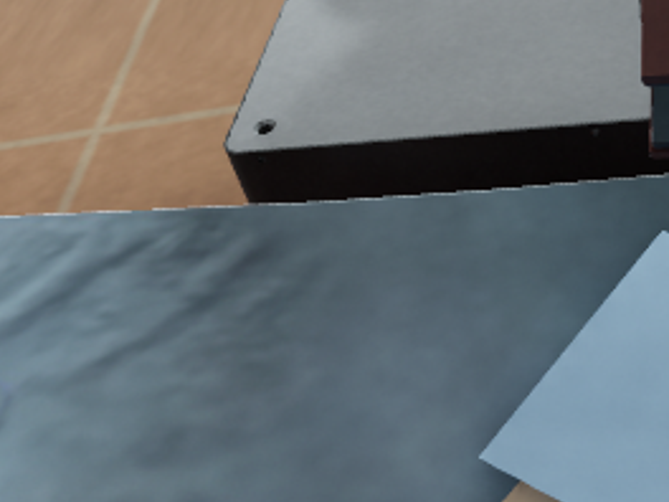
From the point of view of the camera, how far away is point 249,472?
343 millimetres

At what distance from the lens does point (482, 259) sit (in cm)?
38.6

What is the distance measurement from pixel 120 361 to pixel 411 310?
0.114 metres

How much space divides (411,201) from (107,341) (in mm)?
133

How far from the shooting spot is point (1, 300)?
44.0 cm

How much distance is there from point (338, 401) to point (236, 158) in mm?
223

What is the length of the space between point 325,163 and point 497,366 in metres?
0.216

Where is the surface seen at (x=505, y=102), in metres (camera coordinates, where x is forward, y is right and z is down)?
(0.515, 0.085, -0.073)

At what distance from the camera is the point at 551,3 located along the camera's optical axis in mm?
567

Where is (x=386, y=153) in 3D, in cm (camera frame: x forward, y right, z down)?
(52.4, 2.6, -4.9)

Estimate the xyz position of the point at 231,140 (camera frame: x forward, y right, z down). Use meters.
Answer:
(0.555, -0.054, -0.058)

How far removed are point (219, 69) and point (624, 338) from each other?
1.161m

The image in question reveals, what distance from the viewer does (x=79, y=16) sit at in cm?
165.4

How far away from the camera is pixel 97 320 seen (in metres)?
0.416

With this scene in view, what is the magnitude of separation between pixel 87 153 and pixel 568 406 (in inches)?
44.75

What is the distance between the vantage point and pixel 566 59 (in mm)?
527

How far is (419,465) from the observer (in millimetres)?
327

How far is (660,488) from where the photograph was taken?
280 mm
